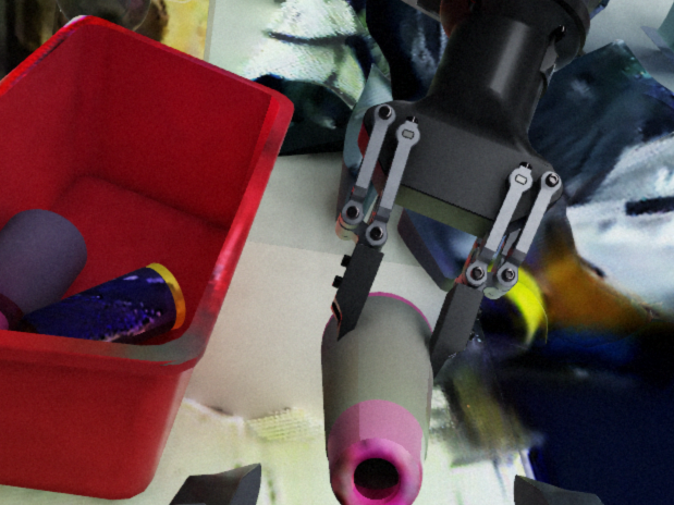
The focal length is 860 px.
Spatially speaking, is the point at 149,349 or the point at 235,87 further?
the point at 235,87

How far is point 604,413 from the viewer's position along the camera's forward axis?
0.750 meters

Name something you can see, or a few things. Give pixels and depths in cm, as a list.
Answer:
- tapered cylinder (359, 369): 29.8 cm

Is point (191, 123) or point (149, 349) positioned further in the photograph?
point (191, 123)

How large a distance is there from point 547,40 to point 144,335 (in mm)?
380

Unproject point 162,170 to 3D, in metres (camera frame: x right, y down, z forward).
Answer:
(-0.160, -0.076, 0.799)

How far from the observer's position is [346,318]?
1.150 ft

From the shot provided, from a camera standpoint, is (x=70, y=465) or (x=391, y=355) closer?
(x=391, y=355)

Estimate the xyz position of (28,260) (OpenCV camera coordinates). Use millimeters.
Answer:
(-222, 6, 628)

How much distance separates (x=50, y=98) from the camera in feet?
2.351

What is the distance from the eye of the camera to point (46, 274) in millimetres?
633

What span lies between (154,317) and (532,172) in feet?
1.156

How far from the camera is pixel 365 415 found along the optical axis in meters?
0.257

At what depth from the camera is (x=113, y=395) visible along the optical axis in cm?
47.3

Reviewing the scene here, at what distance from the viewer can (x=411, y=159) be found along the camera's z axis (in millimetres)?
370

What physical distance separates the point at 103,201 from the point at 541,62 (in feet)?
1.679

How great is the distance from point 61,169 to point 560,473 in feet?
1.640

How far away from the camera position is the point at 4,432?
0.502 m
